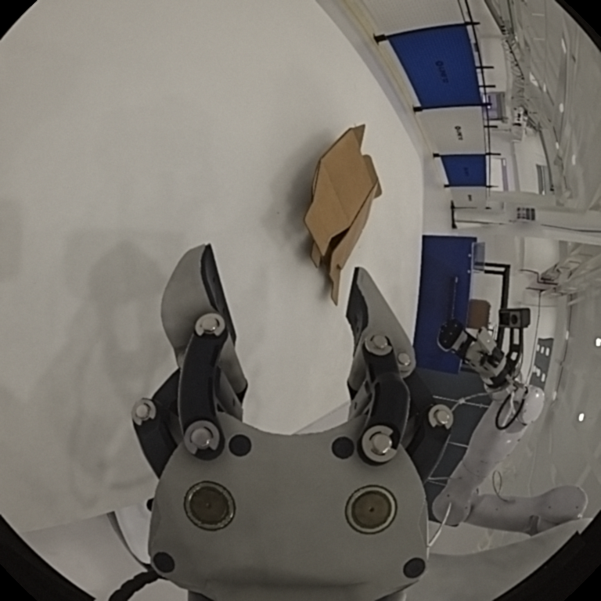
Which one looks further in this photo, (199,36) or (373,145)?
(373,145)

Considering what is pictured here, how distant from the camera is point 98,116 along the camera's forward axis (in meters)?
0.100

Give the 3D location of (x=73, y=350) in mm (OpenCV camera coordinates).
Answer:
(-121, 27, 111)

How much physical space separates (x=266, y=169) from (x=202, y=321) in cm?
18.0

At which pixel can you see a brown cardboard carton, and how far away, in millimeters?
(335,224), 239 millimeters

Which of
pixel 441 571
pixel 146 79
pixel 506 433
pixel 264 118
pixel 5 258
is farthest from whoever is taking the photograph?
pixel 506 433

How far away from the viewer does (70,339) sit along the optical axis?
0.109 meters

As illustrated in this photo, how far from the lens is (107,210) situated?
119mm

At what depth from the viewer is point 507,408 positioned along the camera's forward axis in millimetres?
399

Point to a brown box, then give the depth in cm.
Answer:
(479, 314), 69.8 cm

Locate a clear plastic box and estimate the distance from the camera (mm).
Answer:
(480, 259), 667 mm

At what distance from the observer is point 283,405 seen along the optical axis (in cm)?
26.8

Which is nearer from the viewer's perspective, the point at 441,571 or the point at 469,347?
the point at 441,571

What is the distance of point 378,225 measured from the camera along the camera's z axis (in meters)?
0.432

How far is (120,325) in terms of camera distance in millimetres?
134

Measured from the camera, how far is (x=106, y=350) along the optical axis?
0.127 meters

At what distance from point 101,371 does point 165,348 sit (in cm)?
4.5

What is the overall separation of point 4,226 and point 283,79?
26.5 centimetres

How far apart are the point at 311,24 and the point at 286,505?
17.84 inches

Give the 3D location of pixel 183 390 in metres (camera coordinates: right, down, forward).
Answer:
(-0.030, 0.023, 0.064)
